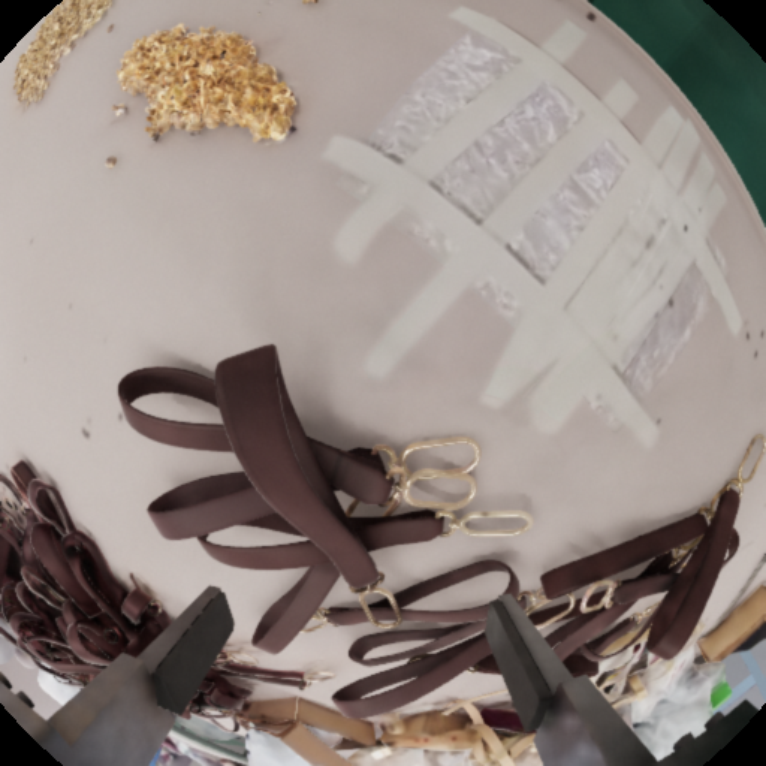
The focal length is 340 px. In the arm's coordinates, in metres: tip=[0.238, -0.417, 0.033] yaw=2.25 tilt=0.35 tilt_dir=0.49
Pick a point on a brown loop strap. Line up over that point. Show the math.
Brown loop strap: at (256, 371)
Spot straight below the gripper: (376, 482)
Offset right in the picture ≈ -0.031 m
Offset up in the picture ≈ 0.067 m
Picture right, in the arm's axes = (cos(yaw), sin(yaw)) = (cos(2.25), sin(2.25)) = (-0.628, 0.778)
Picture up, in the arm's axes = (-sin(yaw), cos(yaw)) = (-0.778, -0.628)
Move = offset right × picture right + offset up × picture up = -0.031 × (-0.628, 0.778) + 0.067 × (-0.778, -0.628) = (-0.033, -0.066) m
Goal = tip + move = (0.238, -0.417) + (-0.033, -0.066) = (0.205, -0.483) m
Distance to move = √((-0.033)² + (-0.066)²) = 0.074 m
Lined up before the move (within 0.02 m)? 0.074 ≥ 0.02, so no
